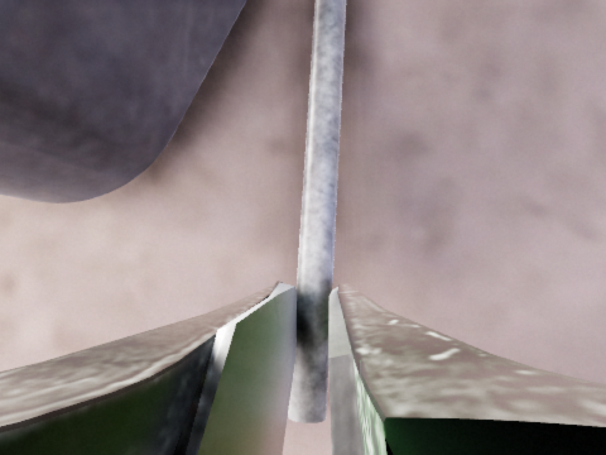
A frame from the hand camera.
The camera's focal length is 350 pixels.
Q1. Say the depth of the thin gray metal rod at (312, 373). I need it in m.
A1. 0.089 m

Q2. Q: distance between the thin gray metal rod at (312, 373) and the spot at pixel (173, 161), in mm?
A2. 86 mm

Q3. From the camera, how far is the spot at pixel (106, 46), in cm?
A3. 7.8 cm

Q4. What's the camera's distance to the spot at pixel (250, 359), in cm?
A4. 4.7 cm

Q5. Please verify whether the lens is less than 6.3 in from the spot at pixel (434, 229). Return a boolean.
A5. True

